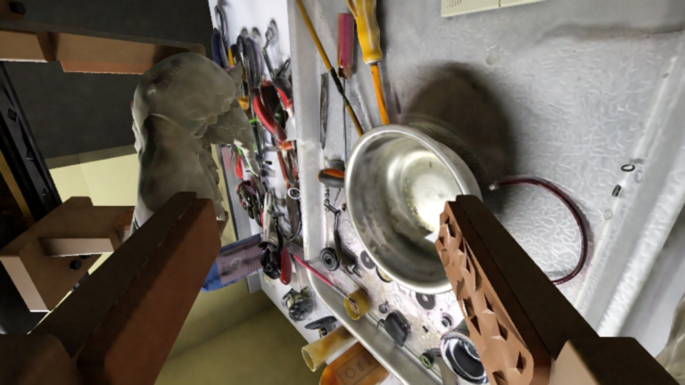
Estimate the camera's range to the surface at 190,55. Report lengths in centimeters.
Approx. 8.6 centimeters
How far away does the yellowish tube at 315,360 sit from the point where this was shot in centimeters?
Approx. 43.5 centimeters
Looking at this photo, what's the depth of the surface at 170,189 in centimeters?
Approx. 7.2 centimeters
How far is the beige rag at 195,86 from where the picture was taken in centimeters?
Approx. 8.8 centimeters
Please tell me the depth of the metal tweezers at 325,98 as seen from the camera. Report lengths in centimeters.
Approx. 37.5 centimeters
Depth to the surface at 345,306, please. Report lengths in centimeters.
Approx. 44.0 centimeters
